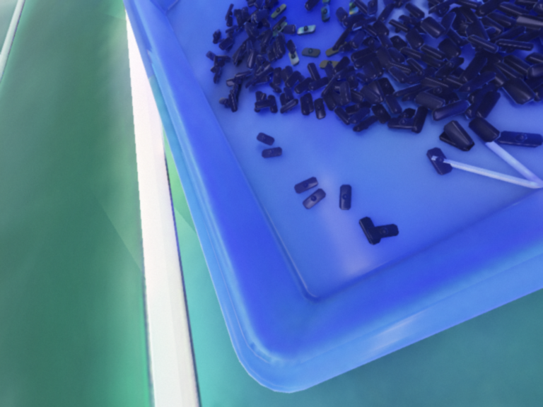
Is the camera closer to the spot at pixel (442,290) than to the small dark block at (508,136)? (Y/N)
Y
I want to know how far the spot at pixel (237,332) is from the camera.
3.3 inches
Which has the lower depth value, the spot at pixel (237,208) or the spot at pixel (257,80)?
the spot at pixel (237,208)
